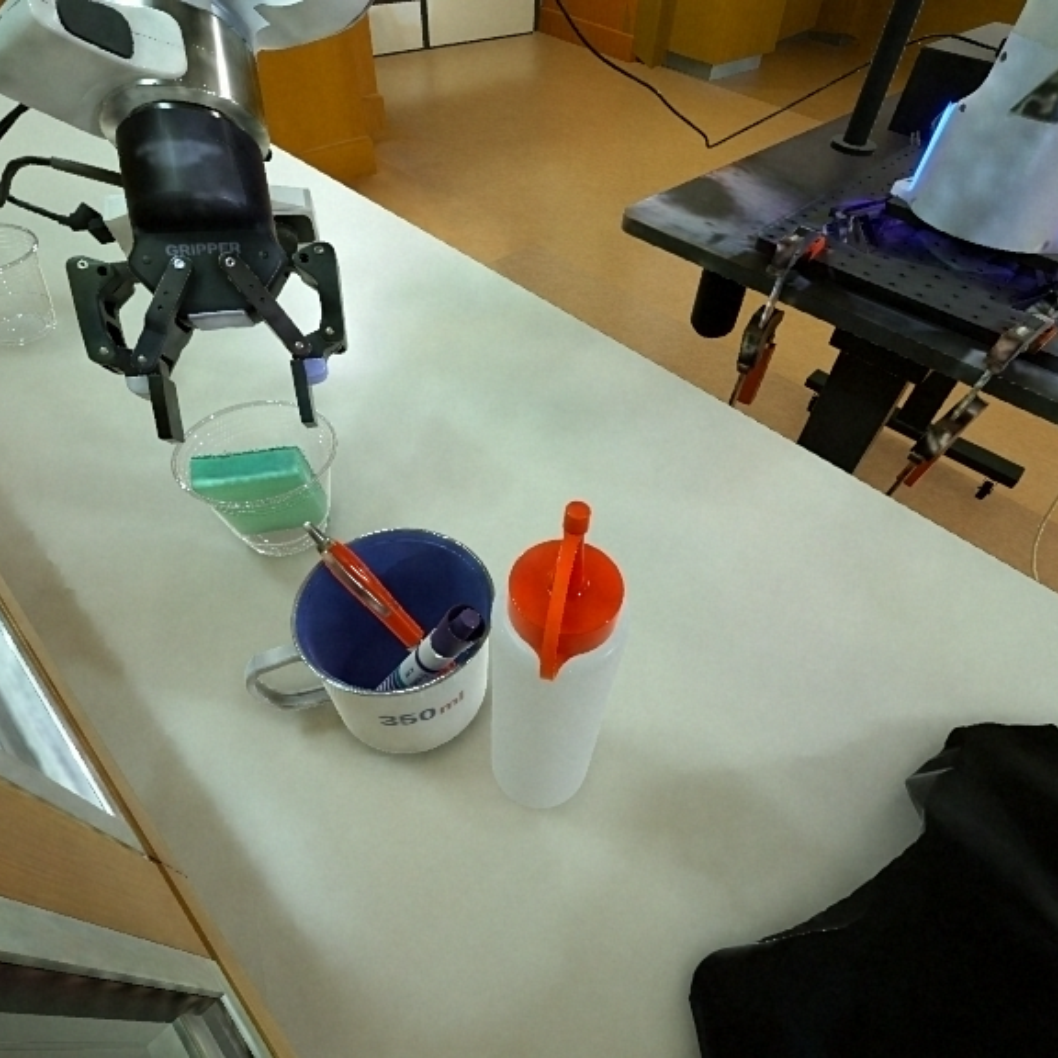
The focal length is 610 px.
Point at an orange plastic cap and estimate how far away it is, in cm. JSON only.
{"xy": [574, 608], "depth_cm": 20.9}
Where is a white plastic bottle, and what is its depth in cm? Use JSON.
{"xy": [546, 766], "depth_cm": 27.9}
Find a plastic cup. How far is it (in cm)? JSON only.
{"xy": [2, 294], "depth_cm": 50.5}
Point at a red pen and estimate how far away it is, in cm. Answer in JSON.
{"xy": [360, 575], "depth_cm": 31.0}
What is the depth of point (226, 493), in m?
0.363
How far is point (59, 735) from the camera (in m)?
0.233
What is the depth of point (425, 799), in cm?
32.6
